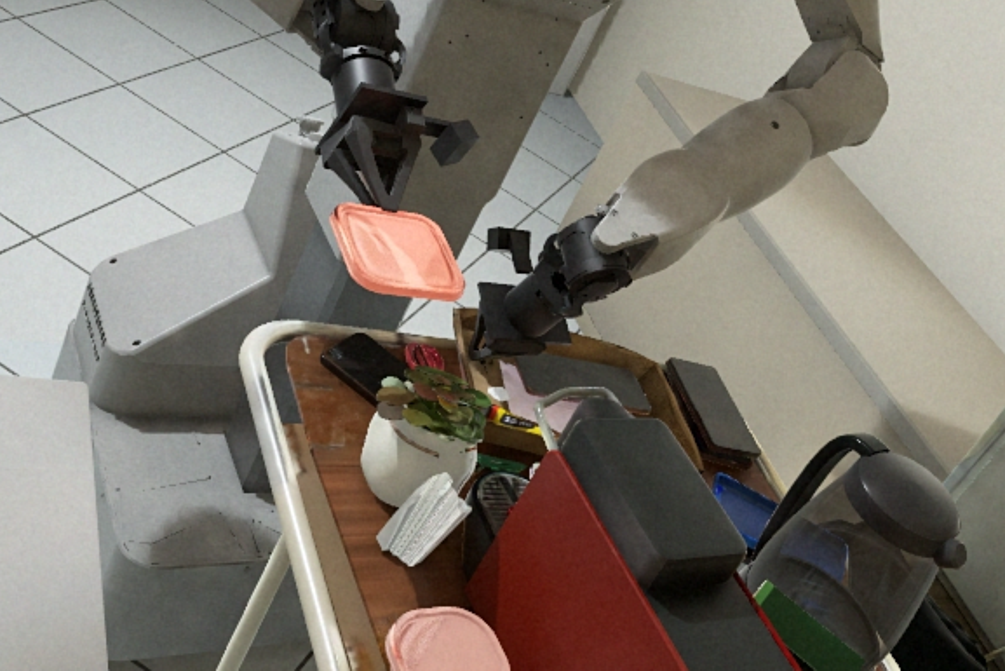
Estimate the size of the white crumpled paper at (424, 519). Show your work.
Real size ≈ 8.0 cm
Opposite edges: (392, 552), (454, 490)
Size in pixels = sqrt((454 - 392)^2 + (552 - 490)^2) = 88 px
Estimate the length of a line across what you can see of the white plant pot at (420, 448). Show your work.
Real size ≈ 10.2 cm
Opposite edges: (369, 425), (477, 453)
Size in pixels = sqrt((477 - 369)^2 + (453 - 425)^2) = 112 px
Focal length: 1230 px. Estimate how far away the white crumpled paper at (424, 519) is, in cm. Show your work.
Depth = focal length * real size / size in pixels = 1230 * 8.0 / 88 = 111.8 cm
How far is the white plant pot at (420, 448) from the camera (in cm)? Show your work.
Depth = focal length * real size / size in pixels = 1230 * 10.2 / 112 = 112.0 cm
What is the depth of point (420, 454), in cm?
109.2
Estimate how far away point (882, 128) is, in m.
2.95
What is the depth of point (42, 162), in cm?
254.0
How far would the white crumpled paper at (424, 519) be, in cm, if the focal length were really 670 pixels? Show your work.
Depth = focal length * real size / size in pixels = 670 * 8.0 / 88 = 60.9 cm
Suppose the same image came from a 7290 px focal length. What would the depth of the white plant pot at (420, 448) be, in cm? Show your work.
Depth = focal length * real size / size in pixels = 7290 * 10.2 / 112 = 663.9 cm
